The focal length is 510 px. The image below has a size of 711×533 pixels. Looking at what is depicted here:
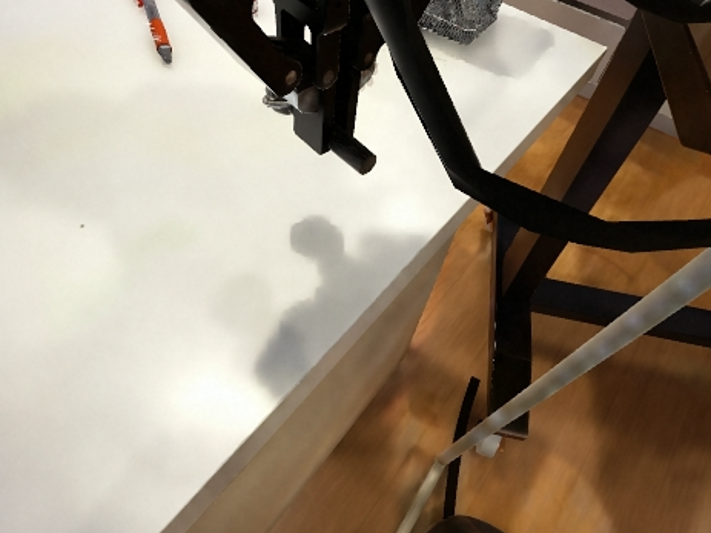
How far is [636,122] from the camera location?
653mm

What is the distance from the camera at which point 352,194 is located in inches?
12.94

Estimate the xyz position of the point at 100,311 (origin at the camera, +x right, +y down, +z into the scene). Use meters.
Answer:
(-0.133, 0.023, 0.261)

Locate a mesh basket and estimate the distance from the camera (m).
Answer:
[435, 25], 0.450 m

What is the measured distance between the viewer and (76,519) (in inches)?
8.05

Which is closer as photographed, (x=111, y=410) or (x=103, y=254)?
(x=111, y=410)

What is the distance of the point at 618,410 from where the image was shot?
41.61 inches

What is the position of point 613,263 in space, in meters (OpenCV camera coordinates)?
(0.657, -0.008, 1.297)

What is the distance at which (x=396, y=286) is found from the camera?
1.006 feet

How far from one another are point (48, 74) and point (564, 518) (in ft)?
3.32

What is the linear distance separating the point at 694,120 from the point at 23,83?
1.762ft

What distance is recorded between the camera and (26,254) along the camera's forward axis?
277 mm

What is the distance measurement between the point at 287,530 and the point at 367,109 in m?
0.76

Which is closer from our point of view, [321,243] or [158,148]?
[321,243]

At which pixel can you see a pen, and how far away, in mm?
(152,17), 410 mm

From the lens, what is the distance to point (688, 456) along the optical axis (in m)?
1.01

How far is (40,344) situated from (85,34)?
28.4cm

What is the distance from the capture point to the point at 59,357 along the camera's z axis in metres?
0.24
